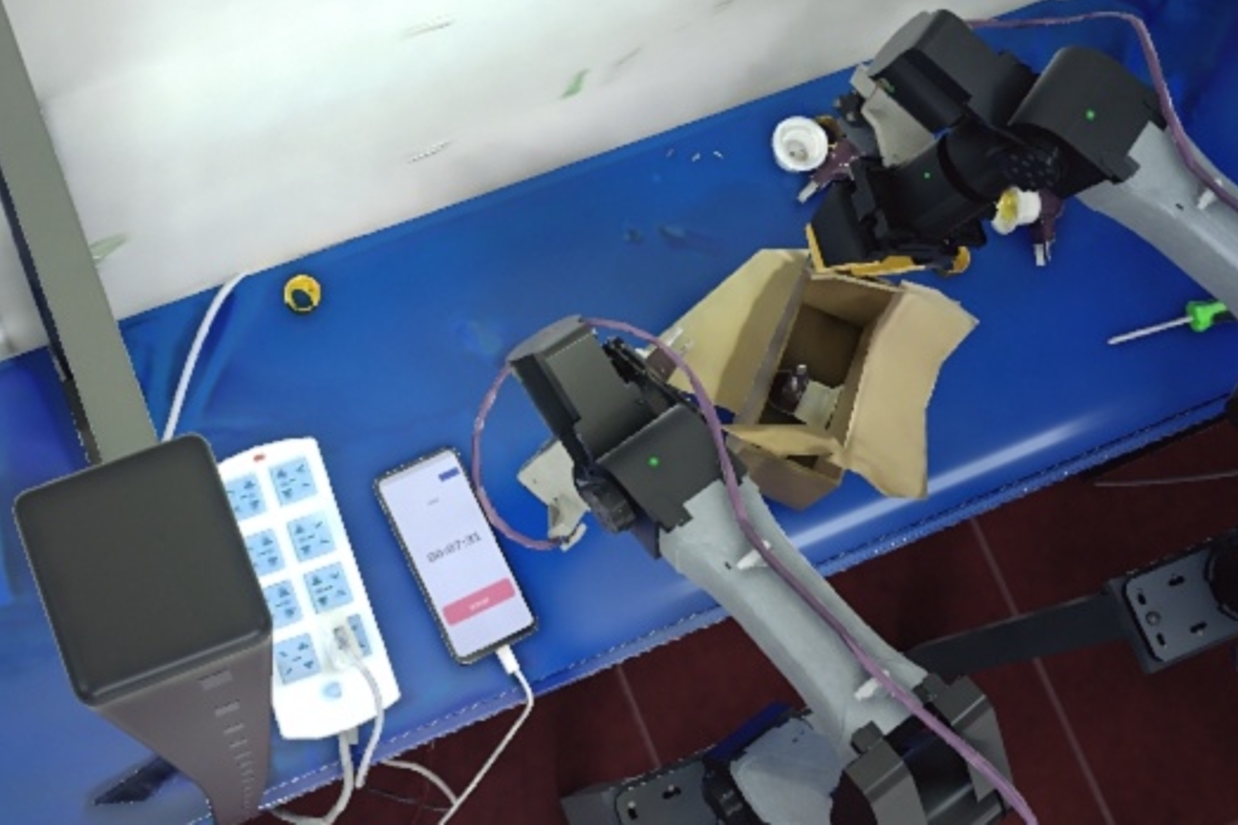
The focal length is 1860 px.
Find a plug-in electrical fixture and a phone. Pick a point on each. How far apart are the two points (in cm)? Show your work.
Plug-in electrical fixture: pixel (812, 404), depth ≈ 152.7 cm
Phone: pixel (458, 541), depth ≈ 149.5 cm
Difference in the image plane ≈ 30.9 cm
Depth difference = 152.7 - 149.5 = 3.2 cm
Distance = √(difference in the image plane² + depth difference²) = √(30.9² + 3.2²) = 31.1 cm
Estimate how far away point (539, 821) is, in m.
2.21
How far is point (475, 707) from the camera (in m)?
1.47
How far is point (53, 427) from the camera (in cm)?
149.3
